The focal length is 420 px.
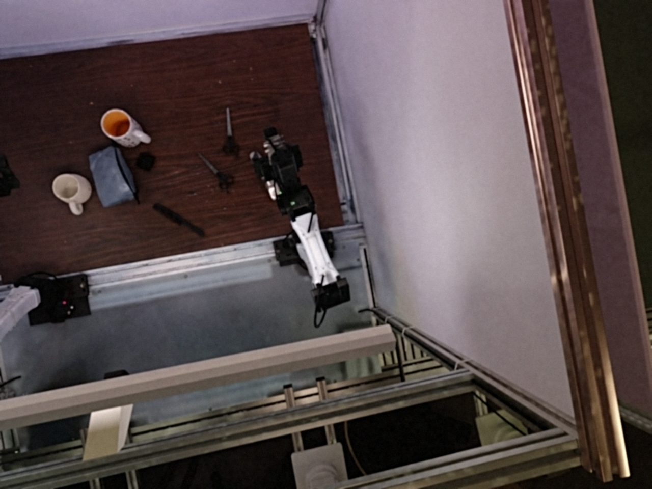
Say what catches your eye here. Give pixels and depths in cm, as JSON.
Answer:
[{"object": "black comb", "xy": [201, 232], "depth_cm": 137.6}, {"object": "patterned white mug", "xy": [126, 128], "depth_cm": 135.1}, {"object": "grey blue pouch", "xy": [119, 181], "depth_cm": 126.8}]

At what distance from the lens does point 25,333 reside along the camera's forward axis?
131.3 centimetres

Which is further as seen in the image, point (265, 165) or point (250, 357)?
point (265, 165)

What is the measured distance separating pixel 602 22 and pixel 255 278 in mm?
1581

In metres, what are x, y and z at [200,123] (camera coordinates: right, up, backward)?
(-0.413, 0.400, -1.385)

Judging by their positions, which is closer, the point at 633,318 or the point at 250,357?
the point at 633,318

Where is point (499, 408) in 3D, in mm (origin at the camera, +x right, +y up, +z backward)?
(947, -894, -2289)

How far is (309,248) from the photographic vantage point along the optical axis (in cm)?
101.6

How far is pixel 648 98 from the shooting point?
1576 mm

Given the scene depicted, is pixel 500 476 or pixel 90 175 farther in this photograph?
pixel 90 175

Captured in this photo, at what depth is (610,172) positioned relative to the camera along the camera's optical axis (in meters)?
0.470

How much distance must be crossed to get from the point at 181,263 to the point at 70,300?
14.10 inches

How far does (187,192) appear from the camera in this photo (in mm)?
1377

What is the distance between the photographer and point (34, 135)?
4.351 feet

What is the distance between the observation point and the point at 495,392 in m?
0.644

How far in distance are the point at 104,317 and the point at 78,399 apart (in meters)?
0.821

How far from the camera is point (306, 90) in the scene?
56.16 inches

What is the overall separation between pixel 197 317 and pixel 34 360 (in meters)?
0.512
